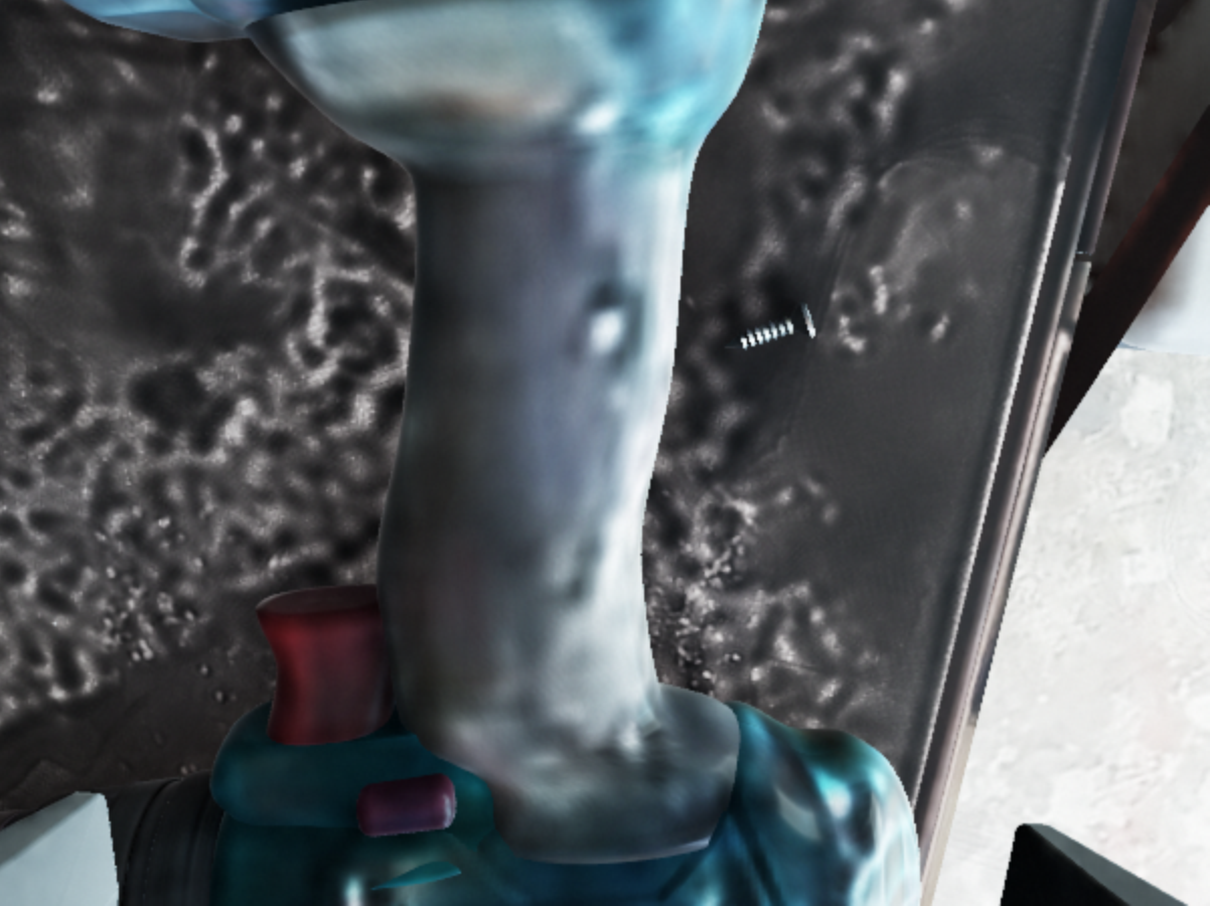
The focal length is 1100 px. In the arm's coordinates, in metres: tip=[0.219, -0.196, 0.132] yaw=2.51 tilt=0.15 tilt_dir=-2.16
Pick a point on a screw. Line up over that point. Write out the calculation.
Screw: pixel (792, 323)
Where the gripper would land: (565, 635)
Error right in the image ≈ 0.038 m
Error up in the image ≈ 0.044 m
Image right, in the arm's axes = (cos(yaw), sin(yaw)) = (cos(2.51), sin(2.51)) = (-0.807, 0.590)
Image up, in the arm's axes = (-sin(yaw), cos(yaw)) = (-0.590, -0.807)
Move = error right · image right + error up · image up = 0.038 · (-0.807, 0.590) + 0.044 · (-0.590, -0.807) = (-0.057, -0.013) m
Target = tip + move = (0.219, -0.196) + (-0.057, -0.013) = (0.162, -0.209) m
Length of the move = √((-0.057)² + (-0.013)²) = 0.058 m
Lined up to begin with (within 0.02 m)? 0.058 ≥ 0.02, so no
